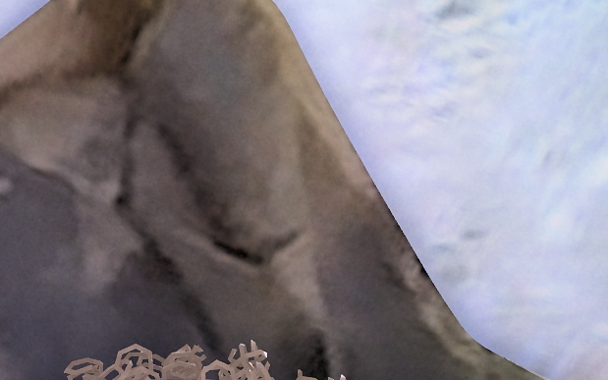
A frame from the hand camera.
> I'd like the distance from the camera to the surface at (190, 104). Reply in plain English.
I'd say 10.3 centimeters.
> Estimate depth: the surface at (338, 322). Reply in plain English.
Approximately 11.4 centimeters.
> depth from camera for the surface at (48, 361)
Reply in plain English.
Roughly 11.9 centimeters from the viewpoint.
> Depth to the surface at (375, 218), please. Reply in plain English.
It's about 11.2 centimeters away.
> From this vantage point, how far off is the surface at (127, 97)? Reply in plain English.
About 10.0 centimeters from the camera.
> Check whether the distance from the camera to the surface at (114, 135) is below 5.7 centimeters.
no
